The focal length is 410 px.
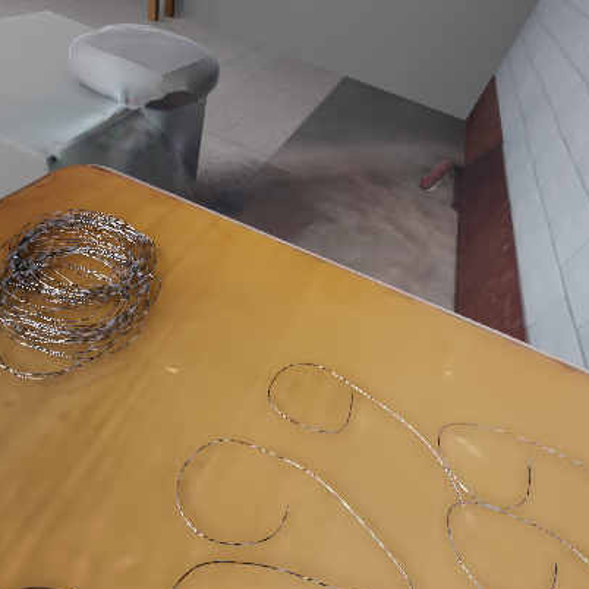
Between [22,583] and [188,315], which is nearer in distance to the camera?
[22,583]

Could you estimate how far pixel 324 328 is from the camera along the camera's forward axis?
0.284m

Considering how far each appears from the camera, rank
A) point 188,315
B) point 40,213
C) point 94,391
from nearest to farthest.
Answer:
point 94,391
point 188,315
point 40,213

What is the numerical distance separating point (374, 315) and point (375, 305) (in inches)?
0.47

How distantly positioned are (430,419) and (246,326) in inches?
4.99

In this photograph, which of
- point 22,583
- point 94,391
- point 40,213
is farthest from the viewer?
point 40,213

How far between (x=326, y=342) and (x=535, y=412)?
147mm

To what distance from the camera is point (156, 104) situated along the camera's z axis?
0.663 m

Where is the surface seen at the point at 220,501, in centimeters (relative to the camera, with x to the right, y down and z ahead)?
(-3.7, 9.8, 17.9)

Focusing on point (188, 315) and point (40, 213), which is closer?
point (188, 315)

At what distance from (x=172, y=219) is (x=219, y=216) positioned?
0.134 feet

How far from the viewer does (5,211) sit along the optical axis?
0.883ft

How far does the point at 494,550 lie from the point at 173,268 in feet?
0.811

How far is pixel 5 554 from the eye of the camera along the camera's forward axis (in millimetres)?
137

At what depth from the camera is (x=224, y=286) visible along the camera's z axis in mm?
284

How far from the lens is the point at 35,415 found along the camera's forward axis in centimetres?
17.8

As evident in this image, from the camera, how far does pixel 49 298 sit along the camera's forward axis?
0.220 metres

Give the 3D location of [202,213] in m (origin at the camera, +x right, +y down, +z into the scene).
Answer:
(-0.081, -0.066, 0.339)

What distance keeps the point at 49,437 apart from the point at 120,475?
0.129 feet

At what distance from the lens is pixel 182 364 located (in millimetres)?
226

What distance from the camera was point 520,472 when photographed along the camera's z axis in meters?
0.248

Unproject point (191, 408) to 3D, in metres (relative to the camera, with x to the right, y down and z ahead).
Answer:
(-0.058, 0.062, 0.208)
